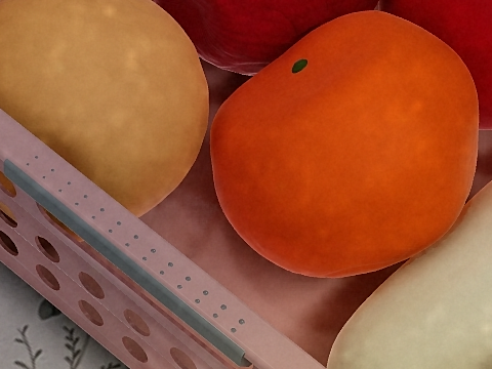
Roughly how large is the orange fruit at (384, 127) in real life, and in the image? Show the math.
Actual size ≈ 8.0 cm
Endpoints: (242, 238), (465, 65)
Size in pixels = sqrt((465 - 242)^2 + (238 - 65)^2) = 282 px
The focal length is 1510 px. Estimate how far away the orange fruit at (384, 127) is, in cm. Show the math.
Depth = focal length * actual size / size in pixels = 1510 * 8.0 / 282 = 42.8 cm
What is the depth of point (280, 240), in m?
0.42
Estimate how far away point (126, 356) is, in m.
0.43
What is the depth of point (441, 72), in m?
0.42
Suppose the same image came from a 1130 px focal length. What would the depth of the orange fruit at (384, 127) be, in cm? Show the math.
Depth = focal length * actual size / size in pixels = 1130 * 8.0 / 282 = 32.1 cm
